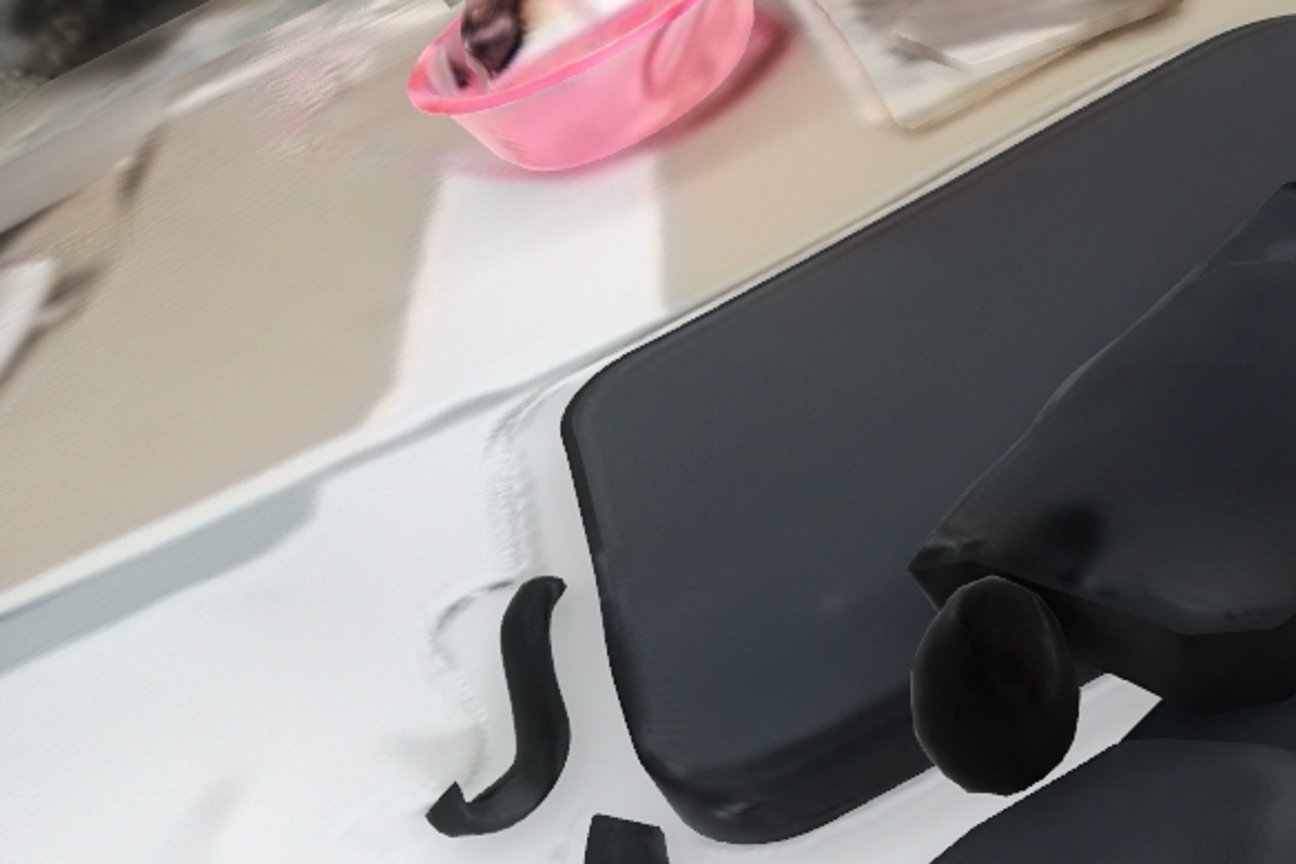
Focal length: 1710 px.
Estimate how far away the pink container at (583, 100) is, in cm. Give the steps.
Physical size: about 21.5 cm
Edge pixels: (410, 98), (724, 78)
Apparent size = sqrt((724 - 410)^2 + (98 - 78)^2) = 315 px
Distance from the camera = focal length * physical size / apparent size = 1710 * 21.5 / 315 = 116.7 cm
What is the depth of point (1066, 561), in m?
0.56
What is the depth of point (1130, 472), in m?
0.59
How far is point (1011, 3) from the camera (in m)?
1.05
